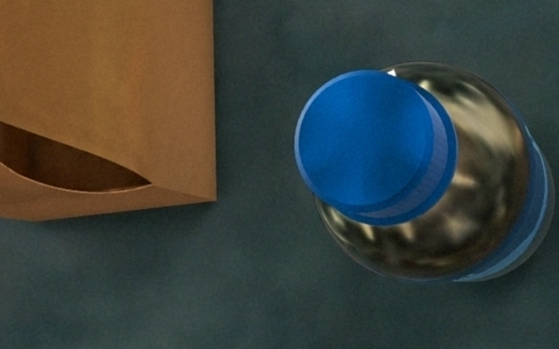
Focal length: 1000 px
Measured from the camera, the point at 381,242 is 9.5 inches away.
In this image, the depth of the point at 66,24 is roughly 13.0 inches.
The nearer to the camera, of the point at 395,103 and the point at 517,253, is the point at 395,103.
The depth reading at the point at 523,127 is 10.0 inches.
